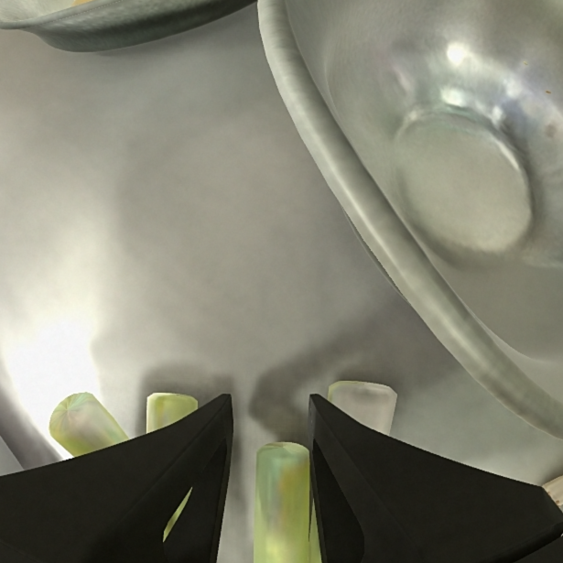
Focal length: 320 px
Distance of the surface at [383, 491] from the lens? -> Estimated at 3.3 cm.
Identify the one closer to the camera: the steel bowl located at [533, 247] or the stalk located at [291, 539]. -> The stalk, by the look of it.
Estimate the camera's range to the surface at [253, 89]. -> Its depth is about 12.3 cm.
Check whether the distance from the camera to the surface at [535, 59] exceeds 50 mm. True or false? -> true
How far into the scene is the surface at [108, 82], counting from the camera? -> Approximately 12.5 cm.
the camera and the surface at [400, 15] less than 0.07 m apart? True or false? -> false
